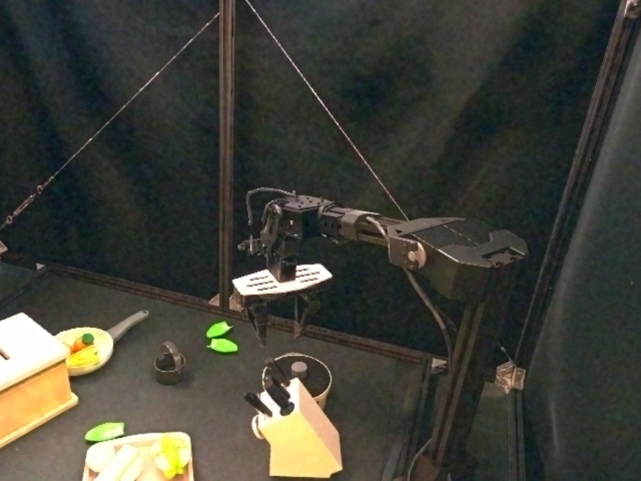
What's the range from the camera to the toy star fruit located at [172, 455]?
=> That's 78.6 centimetres.
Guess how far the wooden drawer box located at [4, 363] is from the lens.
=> The wooden drawer box located at [4, 363] sits about 83.2 centimetres away.
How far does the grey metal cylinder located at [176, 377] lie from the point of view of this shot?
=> That's 97.2 centimetres.
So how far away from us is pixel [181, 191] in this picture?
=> 110.0 centimetres from the camera.
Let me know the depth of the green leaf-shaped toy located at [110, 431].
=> About 87.0 centimetres from the camera.
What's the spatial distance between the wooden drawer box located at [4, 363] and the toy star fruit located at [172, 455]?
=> Close to 29.5 centimetres.
